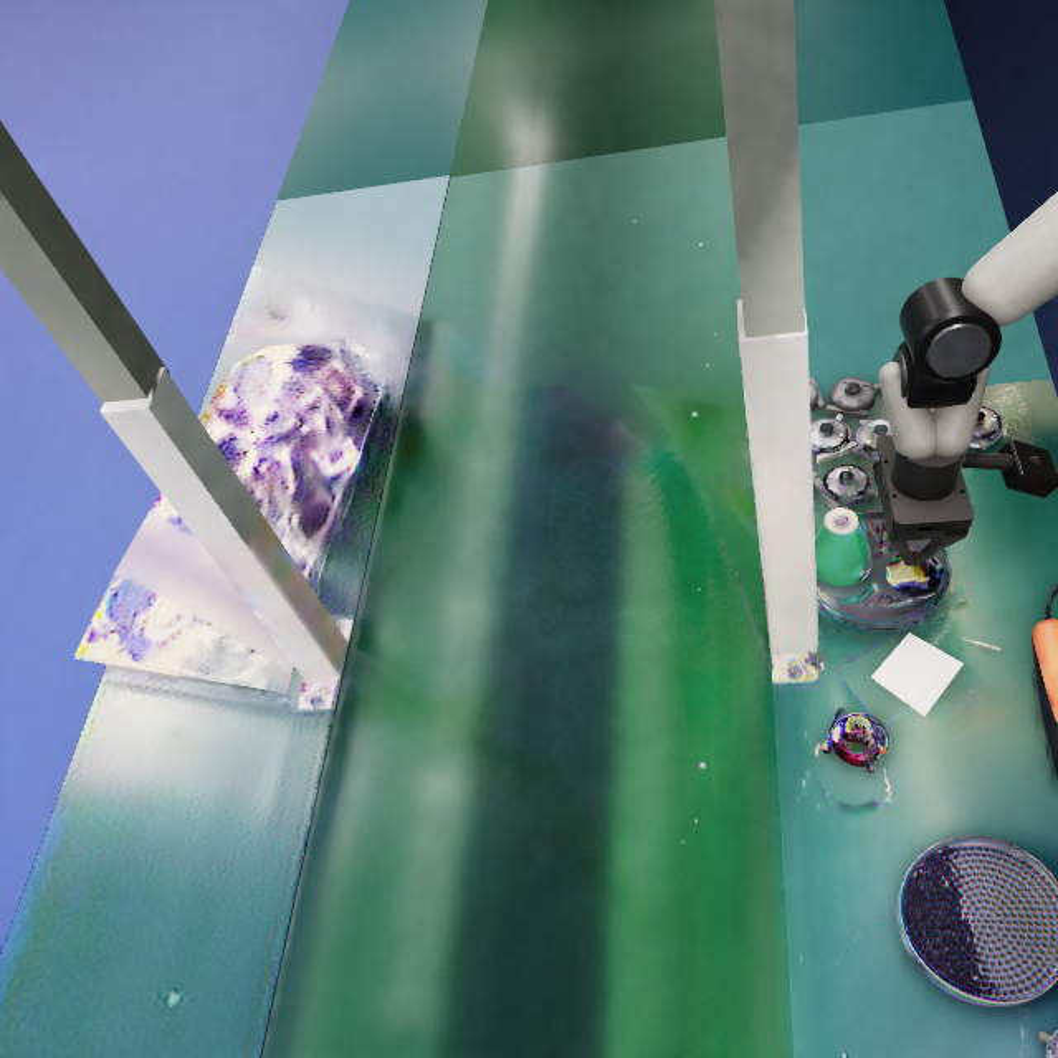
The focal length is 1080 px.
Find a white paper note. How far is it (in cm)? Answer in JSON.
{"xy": [919, 662], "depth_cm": 101.8}
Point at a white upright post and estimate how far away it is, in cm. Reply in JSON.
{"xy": [781, 465], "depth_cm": 83.4}
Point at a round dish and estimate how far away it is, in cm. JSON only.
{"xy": [1009, 956], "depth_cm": 84.1}
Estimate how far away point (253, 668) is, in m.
1.17
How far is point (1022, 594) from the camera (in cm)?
103.9
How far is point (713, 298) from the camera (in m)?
1.39
